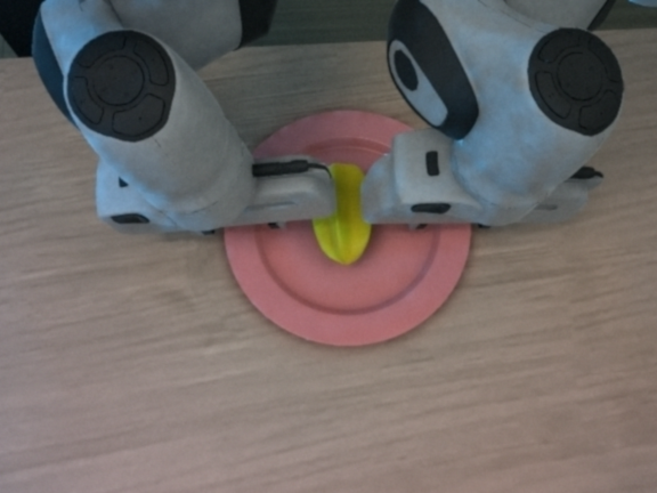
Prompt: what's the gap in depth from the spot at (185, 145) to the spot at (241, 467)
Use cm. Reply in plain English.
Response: 21.5 centimetres behind.

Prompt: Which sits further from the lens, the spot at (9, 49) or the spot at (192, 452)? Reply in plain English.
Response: The spot at (9, 49) is more distant.

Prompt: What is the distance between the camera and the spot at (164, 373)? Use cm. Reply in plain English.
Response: I'd estimate 73.6 centimetres.

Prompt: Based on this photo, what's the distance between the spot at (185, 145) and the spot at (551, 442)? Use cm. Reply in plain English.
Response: That's roughly 44.8 centimetres.

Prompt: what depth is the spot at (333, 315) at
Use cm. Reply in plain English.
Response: Close to 73.6 centimetres.

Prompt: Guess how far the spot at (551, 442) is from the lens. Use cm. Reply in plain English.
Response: Looks like 71.3 centimetres.

